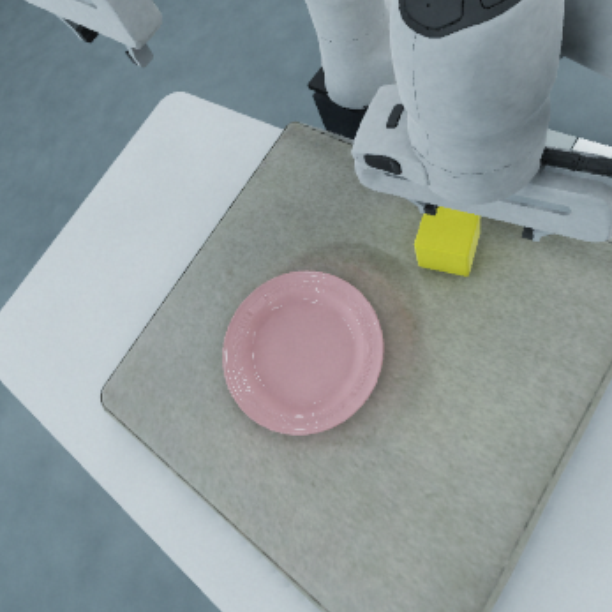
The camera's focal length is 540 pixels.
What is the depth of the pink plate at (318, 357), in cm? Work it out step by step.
True size ≈ 19.8 cm
Edges: (302, 272), (302, 435)
Apparent size = 435 - 272 = 163 px
Distance = focal length * true size / apparent size = 540 * 19.8 / 163 = 65.6 cm
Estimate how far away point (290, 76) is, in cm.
191.5
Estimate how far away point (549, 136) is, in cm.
147.4
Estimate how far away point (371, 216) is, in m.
0.714
